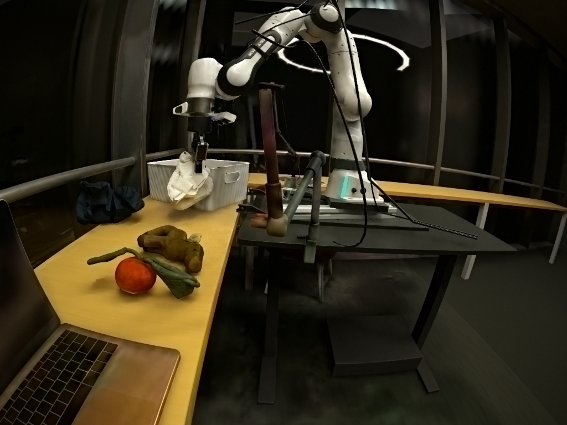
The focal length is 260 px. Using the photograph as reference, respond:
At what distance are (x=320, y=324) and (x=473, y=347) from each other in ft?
3.236

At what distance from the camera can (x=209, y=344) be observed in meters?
1.224

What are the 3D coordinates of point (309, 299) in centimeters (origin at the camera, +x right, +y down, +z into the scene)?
(17.8, 58.7, 171.4)

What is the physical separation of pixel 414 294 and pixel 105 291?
196.2 cm

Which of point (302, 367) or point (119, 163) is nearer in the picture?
point (119, 163)

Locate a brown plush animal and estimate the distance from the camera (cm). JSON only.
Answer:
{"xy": [163, 240], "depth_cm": 53.8}

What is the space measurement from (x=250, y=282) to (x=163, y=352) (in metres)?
1.506

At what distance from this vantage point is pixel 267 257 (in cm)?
227.0

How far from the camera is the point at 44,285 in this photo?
0.366m

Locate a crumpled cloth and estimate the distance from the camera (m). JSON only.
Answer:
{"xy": [191, 184], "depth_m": 0.771}

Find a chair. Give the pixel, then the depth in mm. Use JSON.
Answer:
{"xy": [325, 256], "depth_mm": 1570}

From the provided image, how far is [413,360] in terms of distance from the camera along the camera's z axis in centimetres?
101.6

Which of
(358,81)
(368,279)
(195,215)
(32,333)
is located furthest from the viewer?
(368,279)

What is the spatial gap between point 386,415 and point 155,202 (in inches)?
53.01

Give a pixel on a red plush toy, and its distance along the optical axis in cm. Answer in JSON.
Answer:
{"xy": [142, 271], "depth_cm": 38.9}

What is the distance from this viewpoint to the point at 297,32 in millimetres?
742

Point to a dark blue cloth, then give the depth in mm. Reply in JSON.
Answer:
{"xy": [98, 197], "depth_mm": 680}

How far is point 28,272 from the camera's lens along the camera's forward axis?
247 mm

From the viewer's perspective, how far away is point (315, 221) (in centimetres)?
63.6

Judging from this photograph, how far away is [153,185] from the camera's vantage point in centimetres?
104.2

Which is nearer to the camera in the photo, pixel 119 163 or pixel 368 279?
pixel 119 163

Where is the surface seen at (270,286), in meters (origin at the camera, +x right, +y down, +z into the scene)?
(-0.052, 0.298, 1.023)
